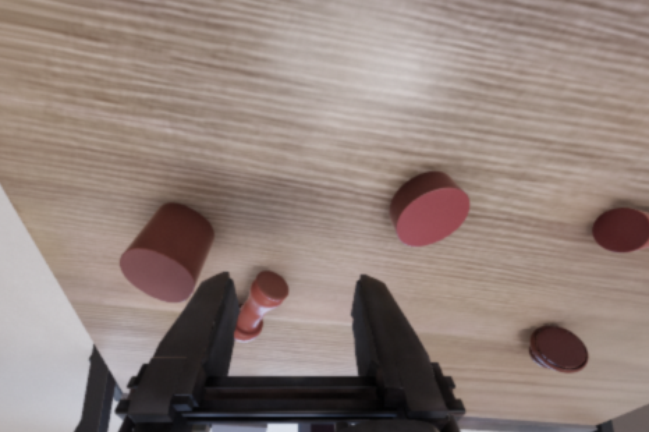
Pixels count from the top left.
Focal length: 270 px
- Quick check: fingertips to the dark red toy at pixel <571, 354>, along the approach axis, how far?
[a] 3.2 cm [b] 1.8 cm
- a
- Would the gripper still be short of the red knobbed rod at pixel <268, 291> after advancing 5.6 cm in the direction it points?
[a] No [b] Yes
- a
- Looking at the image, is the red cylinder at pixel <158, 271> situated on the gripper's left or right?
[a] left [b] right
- a
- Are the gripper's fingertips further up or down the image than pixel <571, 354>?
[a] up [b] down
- a
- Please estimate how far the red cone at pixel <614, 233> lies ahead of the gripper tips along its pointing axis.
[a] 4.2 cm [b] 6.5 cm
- a
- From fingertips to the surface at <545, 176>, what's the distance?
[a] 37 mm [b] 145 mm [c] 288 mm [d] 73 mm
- b
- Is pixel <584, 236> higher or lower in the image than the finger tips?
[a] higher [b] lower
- a
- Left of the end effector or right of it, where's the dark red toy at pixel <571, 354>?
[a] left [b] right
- b
